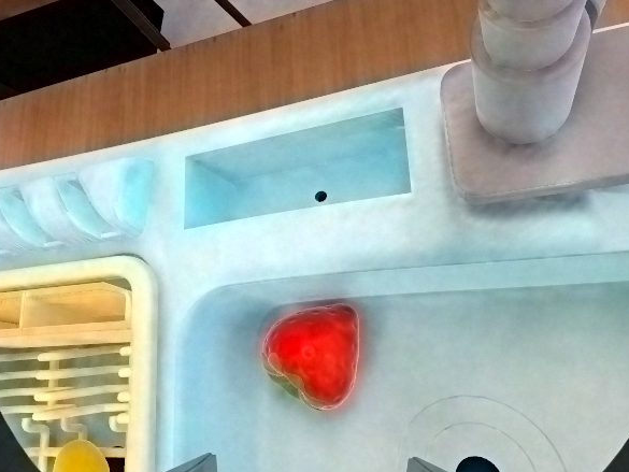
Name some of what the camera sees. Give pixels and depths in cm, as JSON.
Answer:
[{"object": "red strawberry", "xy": [290, 354], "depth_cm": 19.5}, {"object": "yellow dish rack", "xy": [109, 303], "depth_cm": 22.5}]

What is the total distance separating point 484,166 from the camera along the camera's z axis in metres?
0.16

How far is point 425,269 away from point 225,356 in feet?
0.33

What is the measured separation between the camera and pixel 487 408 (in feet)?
0.68

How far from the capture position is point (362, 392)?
22.5cm

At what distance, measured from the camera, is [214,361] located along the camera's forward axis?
21.4 cm

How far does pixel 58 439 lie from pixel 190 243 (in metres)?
0.15

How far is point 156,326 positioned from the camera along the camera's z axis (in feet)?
0.65

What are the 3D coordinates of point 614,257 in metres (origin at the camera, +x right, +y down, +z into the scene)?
(0.093, 0.006, 0.155)

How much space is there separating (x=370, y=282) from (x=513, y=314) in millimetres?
64

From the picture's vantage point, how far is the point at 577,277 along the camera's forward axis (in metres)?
0.19

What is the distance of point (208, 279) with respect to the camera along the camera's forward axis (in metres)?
0.20

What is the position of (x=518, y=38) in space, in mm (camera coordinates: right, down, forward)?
(44, -43, 105)

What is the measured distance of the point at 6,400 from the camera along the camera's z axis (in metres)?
0.27
